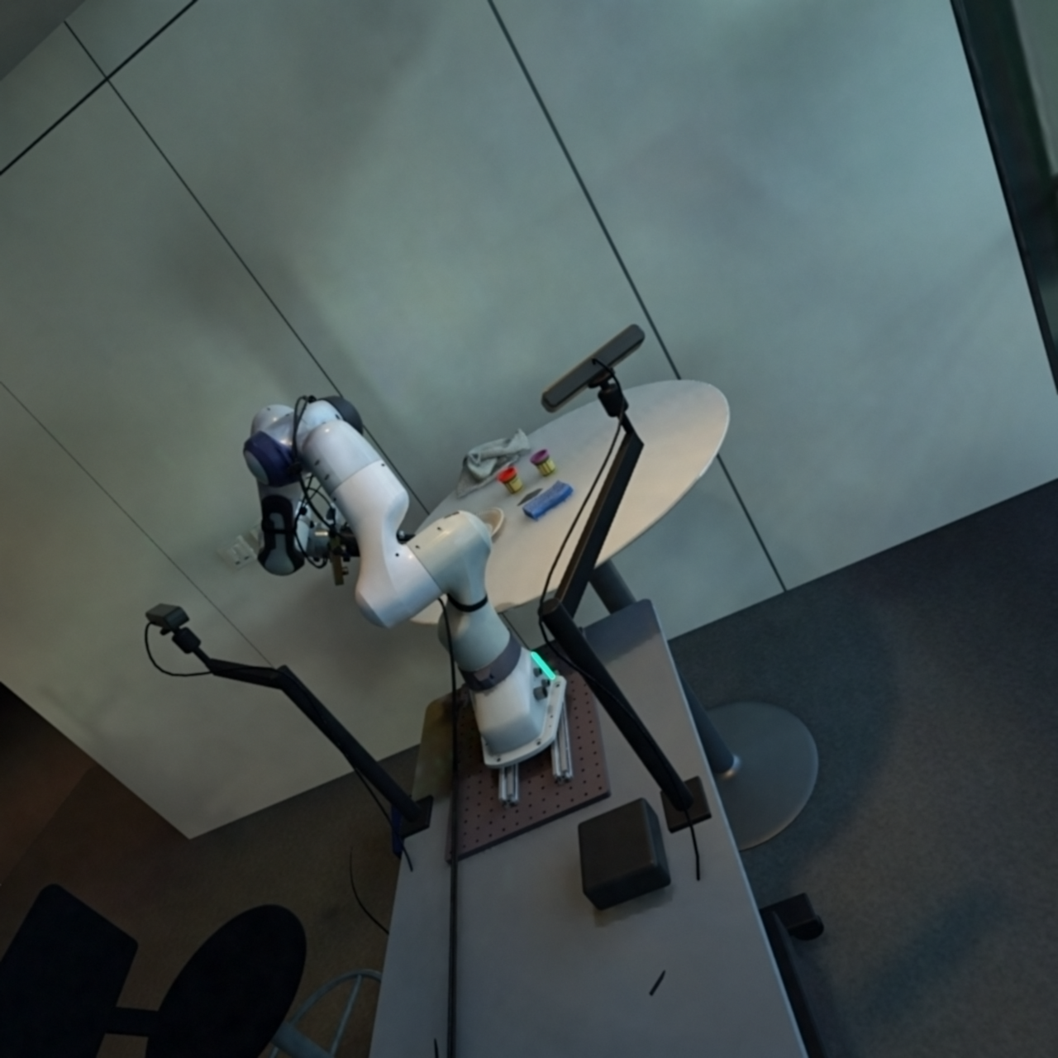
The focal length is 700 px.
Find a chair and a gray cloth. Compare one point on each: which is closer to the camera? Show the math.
Chair: pixel (220, 1018), depth ~ 147.5 cm
Gray cloth: pixel (485, 461), depth ~ 197.1 cm
Depths: 147.5 < 197.1
Closer: chair
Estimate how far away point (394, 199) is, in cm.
202.3
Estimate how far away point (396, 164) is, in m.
1.98
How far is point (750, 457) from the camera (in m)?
2.36
